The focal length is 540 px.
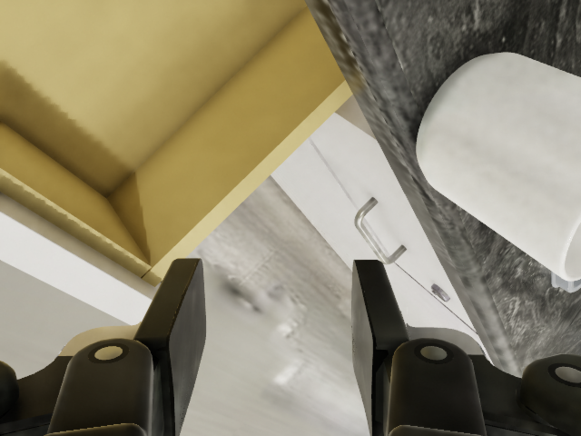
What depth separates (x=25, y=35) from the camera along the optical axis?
0.938ft

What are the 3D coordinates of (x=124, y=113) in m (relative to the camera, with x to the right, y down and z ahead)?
(-0.105, -0.066, 0.341)

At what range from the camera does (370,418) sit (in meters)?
0.096

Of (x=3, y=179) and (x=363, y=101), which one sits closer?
(x=3, y=179)

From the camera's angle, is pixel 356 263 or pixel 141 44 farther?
pixel 141 44

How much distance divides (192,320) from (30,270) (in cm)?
16.6

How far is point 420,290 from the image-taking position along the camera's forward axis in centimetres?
75.0

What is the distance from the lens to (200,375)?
1.776m

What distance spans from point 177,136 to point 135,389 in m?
0.308

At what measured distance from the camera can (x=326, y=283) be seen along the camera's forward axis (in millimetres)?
1905

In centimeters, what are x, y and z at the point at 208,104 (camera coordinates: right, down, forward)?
(-5.6, -7.8, 36.9)

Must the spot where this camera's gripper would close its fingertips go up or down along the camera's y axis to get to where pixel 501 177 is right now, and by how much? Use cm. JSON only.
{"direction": "up", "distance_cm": 3.6}

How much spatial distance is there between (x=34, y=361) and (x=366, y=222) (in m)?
1.065

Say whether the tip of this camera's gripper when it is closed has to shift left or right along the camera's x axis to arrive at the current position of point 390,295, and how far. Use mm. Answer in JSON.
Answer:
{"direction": "right", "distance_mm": 22}

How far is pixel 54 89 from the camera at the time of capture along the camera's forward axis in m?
0.309

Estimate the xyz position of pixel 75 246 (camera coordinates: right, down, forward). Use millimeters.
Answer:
(-106, 14, 266)

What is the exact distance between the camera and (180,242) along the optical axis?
31.7 cm

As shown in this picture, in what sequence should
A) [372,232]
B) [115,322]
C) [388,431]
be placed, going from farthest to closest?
[115,322] > [372,232] > [388,431]

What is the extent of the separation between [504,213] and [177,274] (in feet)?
0.540

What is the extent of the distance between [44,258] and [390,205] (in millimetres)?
304

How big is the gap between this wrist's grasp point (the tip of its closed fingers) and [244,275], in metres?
1.514

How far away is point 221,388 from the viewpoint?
1889mm

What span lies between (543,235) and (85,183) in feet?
0.891

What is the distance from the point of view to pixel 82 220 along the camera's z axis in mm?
275

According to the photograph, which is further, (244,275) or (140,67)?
(244,275)

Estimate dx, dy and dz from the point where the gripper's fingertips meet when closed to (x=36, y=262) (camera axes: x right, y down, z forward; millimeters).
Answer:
(-113, 1, 116)

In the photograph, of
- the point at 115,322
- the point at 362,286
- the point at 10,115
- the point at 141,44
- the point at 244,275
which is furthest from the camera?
the point at 244,275
